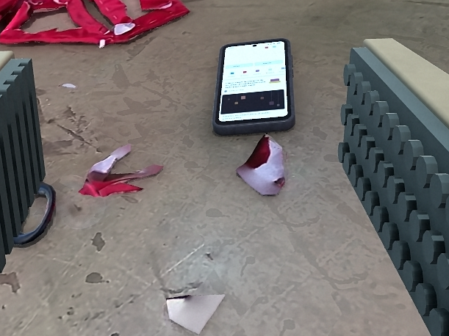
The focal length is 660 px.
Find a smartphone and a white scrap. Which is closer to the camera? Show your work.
Smartphone: pixel (253, 81), depth ≈ 69.9 cm
White scrap: pixel (202, 309), depth ≈ 47.9 cm
Comparison: 47.9 < 69.9
Closer: white scrap
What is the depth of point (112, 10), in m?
0.93
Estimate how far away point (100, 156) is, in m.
0.66
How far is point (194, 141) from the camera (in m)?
0.65
